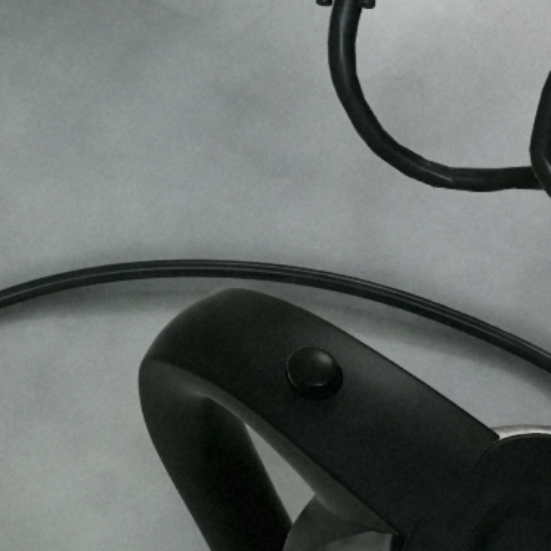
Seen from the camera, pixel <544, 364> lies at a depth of 90.3 cm.
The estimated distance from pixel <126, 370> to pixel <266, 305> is 21.3 cm.
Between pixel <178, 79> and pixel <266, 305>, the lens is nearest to pixel <266, 305>.
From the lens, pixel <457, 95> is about 97.2 cm away.
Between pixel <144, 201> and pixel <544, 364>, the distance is 16.8 cm.
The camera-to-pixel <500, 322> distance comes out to 92.0 cm.
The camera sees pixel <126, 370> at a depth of 91.1 cm.
